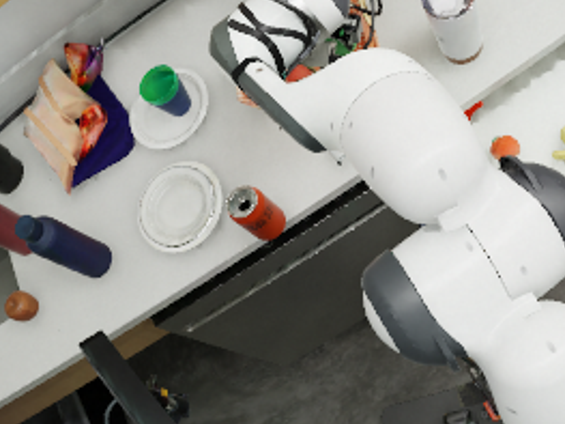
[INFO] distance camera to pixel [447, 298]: 0.54 m
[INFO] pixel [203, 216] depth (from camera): 1.25 m
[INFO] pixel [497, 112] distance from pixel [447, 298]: 0.83 m
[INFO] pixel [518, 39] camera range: 1.14 m
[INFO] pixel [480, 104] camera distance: 1.29 m
